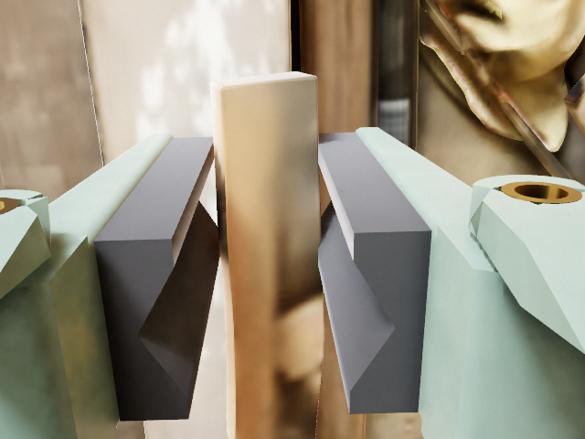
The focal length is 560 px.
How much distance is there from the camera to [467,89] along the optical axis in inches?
6.99

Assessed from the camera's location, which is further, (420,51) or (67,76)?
(420,51)

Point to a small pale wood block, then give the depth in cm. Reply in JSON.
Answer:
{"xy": [287, 337], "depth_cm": 10.1}

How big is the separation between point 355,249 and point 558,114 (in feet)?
0.51

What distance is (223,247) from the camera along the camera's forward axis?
0.316ft

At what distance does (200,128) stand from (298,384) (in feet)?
0.19

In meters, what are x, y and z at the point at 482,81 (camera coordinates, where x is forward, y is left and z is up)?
(0.177, -0.059, 0.043)

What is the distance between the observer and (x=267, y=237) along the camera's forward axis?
94mm

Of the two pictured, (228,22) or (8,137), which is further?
(8,137)

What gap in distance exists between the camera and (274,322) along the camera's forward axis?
0.10 metres

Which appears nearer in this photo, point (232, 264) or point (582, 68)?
point (232, 264)

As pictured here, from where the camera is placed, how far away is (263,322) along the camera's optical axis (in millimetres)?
99

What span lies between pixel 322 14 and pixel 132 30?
62 mm

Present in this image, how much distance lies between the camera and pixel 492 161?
0.19 metres

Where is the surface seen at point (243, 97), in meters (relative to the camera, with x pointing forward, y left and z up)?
(0.085, 0.008, 0.019)

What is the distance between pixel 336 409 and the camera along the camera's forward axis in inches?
7.98

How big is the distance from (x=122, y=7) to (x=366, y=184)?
7.3 centimetres

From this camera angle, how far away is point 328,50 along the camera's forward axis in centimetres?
15.9
